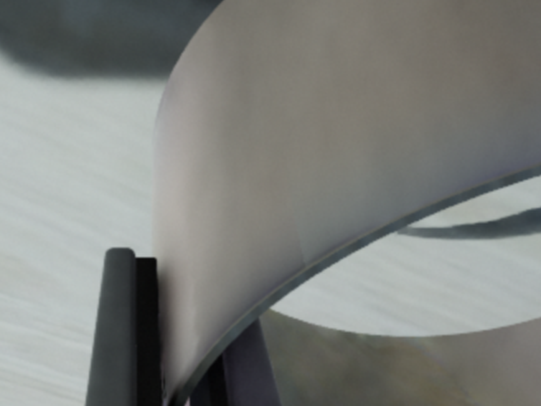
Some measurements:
- farther one between pixel (x=55, y=330) and pixel (x=315, y=104): pixel (x=55, y=330)
- pixel (x=376, y=304)-pixel (x=401, y=179) closer to camera: pixel (x=401, y=179)
- depth reading for pixel (x=373, y=213): 8.9 centimetres
- pixel (x=302, y=258) distance from viewpoint: 9.2 centimetres
- pixel (x=55, y=330)–pixel (x=302, y=258) distance: 17.8 centimetres
- camera-to-pixel (x=2, y=56) distance: 18.2 centimetres
